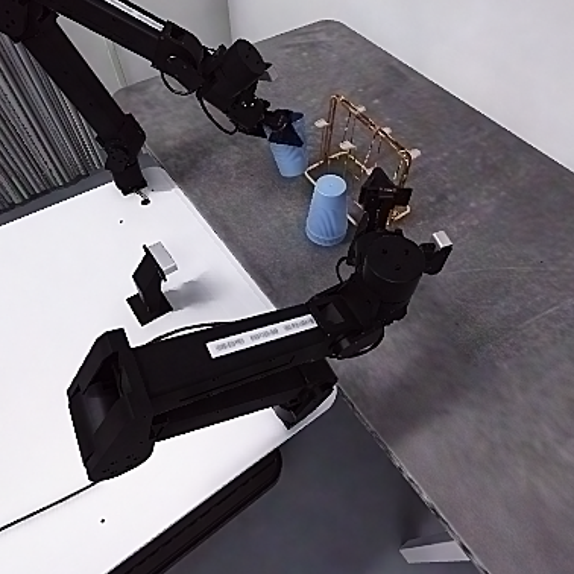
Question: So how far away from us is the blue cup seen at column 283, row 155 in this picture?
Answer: 825 millimeters

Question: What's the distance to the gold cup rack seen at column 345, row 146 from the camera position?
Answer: 806 millimeters

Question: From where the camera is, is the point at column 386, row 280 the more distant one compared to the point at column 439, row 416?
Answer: no

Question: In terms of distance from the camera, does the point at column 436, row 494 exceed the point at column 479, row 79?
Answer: no

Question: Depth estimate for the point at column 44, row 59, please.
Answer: 695 millimeters

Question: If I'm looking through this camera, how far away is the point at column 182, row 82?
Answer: 682 millimeters

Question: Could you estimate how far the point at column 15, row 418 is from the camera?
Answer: 669 millimeters

